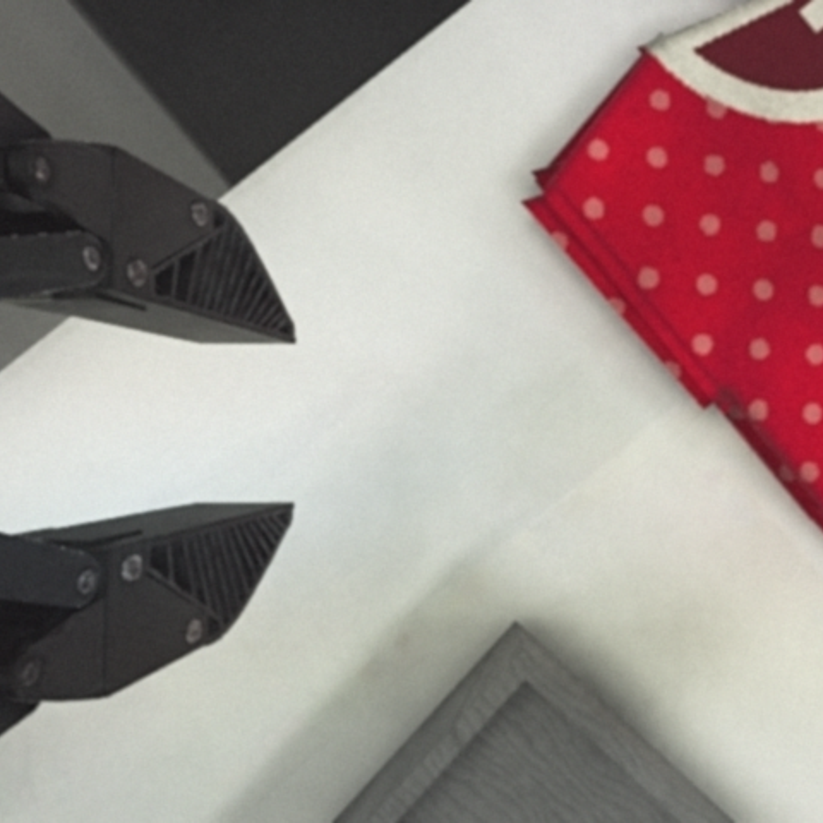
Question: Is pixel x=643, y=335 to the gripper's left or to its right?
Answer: right

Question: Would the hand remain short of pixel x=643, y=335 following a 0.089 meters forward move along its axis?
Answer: yes

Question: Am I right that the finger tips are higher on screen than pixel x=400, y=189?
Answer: no

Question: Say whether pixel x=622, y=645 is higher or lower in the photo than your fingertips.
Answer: lower

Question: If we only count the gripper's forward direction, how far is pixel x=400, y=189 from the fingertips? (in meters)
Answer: 0.130 meters

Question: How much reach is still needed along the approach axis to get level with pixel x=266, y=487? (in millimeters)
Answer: 120 millimeters

